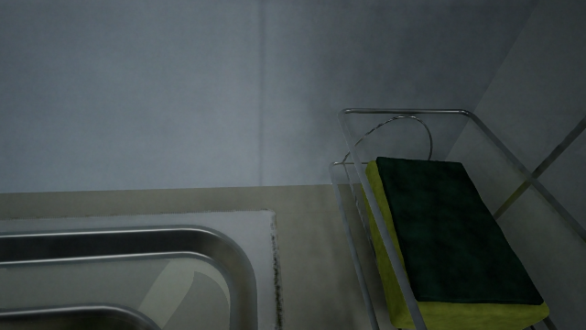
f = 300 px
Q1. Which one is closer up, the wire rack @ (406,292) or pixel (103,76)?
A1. The closer one is the wire rack @ (406,292).

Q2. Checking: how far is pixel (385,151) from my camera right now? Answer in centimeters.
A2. The camera is 23.0 centimeters from pixel (385,151).

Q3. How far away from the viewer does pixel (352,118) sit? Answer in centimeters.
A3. I'd estimate 20.5 centimeters.

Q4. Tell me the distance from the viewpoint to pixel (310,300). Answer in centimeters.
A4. The depth is 17.9 centimeters.

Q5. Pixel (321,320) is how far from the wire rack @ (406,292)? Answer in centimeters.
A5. I get 7.9 centimeters.

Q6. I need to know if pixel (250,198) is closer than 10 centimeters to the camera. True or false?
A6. false

